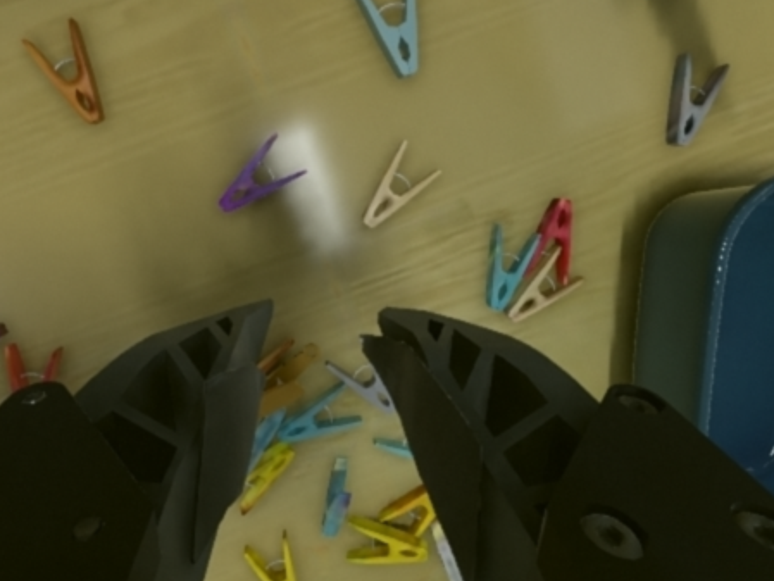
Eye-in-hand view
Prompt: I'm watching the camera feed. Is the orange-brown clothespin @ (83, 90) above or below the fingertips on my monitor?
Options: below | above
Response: above

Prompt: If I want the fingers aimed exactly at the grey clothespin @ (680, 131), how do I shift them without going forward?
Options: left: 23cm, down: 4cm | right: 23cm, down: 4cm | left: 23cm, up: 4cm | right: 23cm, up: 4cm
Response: right: 23cm, up: 4cm

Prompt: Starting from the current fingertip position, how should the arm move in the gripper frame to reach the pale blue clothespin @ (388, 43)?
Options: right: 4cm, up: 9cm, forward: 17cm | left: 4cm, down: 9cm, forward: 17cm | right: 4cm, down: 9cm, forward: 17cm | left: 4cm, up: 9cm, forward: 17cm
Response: right: 4cm, up: 9cm, forward: 17cm

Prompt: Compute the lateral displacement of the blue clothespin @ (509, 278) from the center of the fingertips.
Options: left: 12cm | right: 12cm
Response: right: 12cm

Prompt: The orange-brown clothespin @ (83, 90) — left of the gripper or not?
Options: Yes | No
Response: Yes

